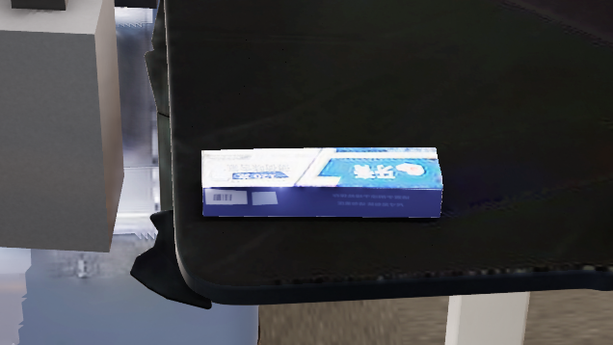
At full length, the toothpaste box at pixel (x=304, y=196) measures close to 0.8 ft.
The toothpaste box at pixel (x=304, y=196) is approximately 0.2 ft in width.
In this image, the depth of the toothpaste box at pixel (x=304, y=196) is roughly 5.7 ft.
